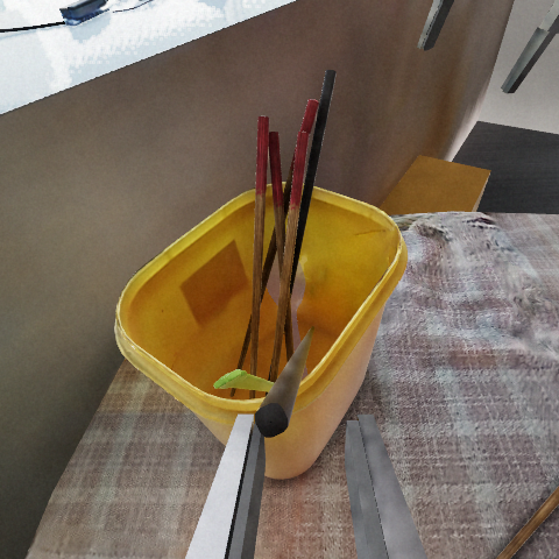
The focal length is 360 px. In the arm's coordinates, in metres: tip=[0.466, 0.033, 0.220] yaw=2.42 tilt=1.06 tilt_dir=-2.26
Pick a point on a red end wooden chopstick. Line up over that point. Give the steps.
Red end wooden chopstick: at (260, 171)
Going straight down, the gripper lands at: (319, 541)
Offset right in the image ≈ -0.029 m
Offset up in the image ≈ 0.165 m
Image right, in the arm's axes = (cos(yaw), sin(yaw)) = (cos(2.42), sin(2.42)) = (-0.751, 0.661)
Image up, in the arm's axes = (-sin(yaw), cos(yaw)) = (-0.661, -0.751)
Move = offset right × image right + offset up × image up = -0.029 × (-0.751, 0.661) + 0.165 × (-0.661, -0.751) = (-0.087, -0.143) m
New position = tip + move = (0.466, 0.033) + (-0.087, -0.143) = (0.379, -0.110) m
Length of the move = √((-0.087)² + (-0.143)²) = 0.167 m
Lined up to begin with (within 0.02 m)? 0.167 ≥ 0.02, so no
